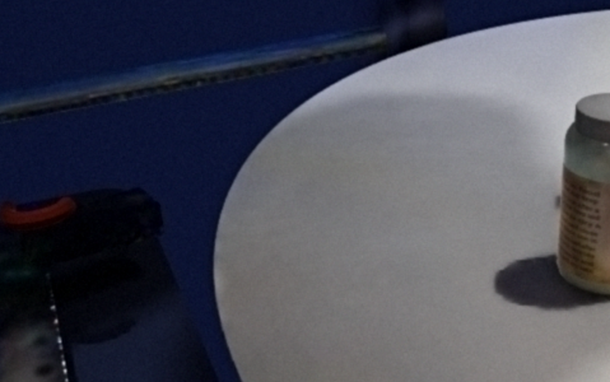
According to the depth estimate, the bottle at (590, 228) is 0.457 metres from the camera.
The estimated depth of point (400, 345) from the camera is 0.444 metres.
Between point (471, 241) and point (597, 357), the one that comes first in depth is point (597, 357).
